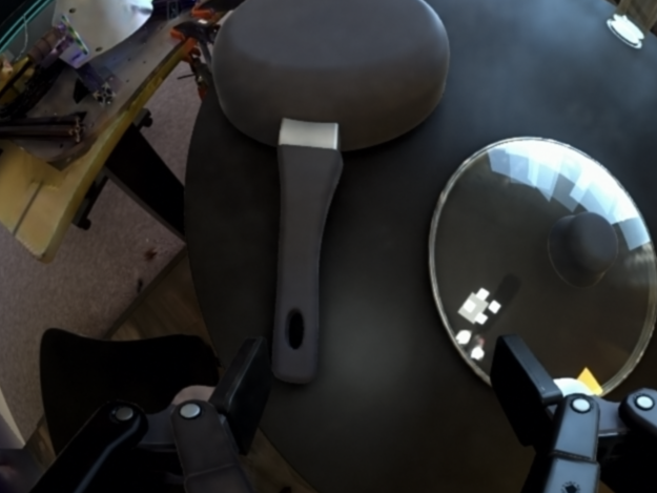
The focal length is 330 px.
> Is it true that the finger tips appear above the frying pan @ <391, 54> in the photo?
no
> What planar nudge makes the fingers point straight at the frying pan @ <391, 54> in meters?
0.015 m right, 0.153 m up
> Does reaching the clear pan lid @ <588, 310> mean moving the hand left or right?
right
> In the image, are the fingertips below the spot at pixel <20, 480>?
no
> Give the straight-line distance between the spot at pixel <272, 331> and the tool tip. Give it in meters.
0.151 m
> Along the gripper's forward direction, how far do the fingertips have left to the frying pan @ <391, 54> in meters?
0.167 m
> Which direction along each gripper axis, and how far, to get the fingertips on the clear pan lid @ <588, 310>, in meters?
0.176 m right, 0.052 m down, 0.098 m forward
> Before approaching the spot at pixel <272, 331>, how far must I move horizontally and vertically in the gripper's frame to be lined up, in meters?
0.079 m left, 0.065 m down
